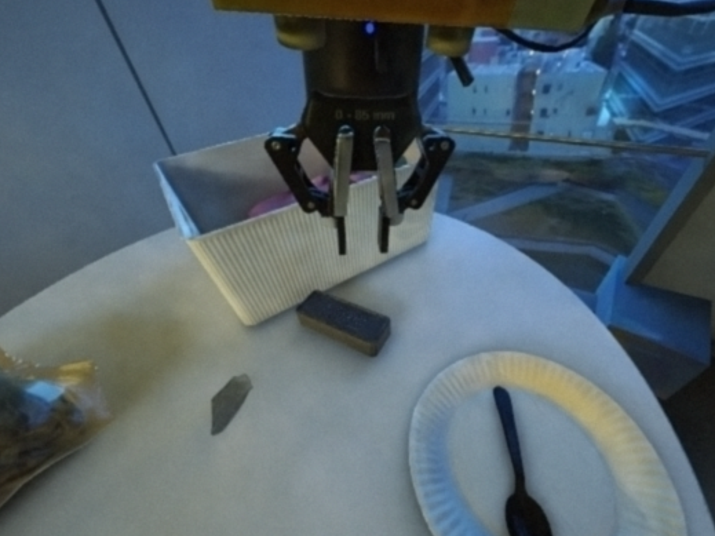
Ranking the dark grey eraser block at (325,317) and pixel (43,236) by depth, the farther comes out as pixel (43,236).
Pixel (39,259) sits 28.6 in from the camera.
The distance from the camera to pixel (42,149) is 27.1 in.
The distance separating pixel (43,236) and the dark grey eraser block at (325,317) is roughly 29.3 in.
In this image, the depth of pixel (513,398) is roughly 12.2 in.
